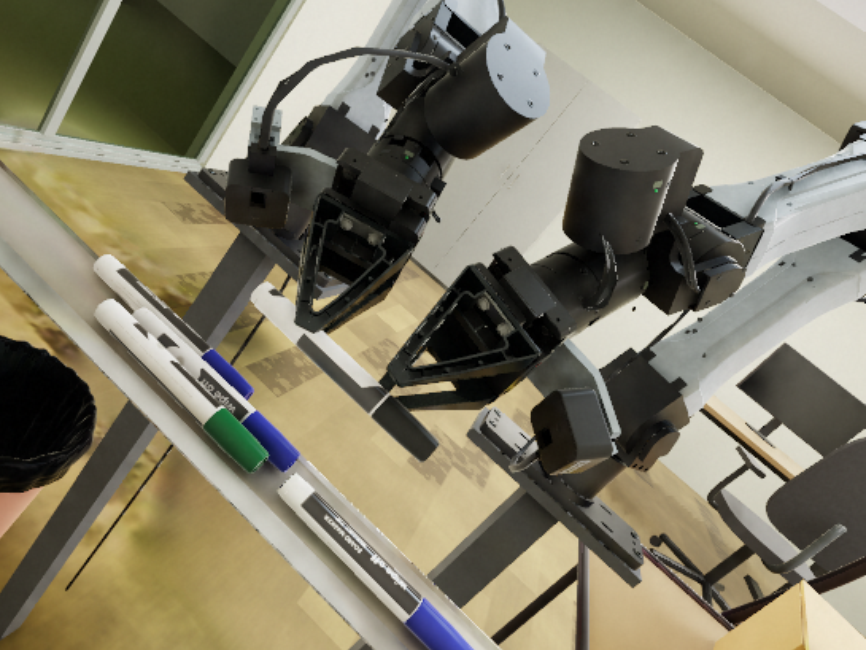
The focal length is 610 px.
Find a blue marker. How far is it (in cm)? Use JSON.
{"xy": [404, 599], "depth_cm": 33.0}
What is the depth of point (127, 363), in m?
0.36
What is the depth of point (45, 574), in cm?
89.1
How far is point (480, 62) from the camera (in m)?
0.36
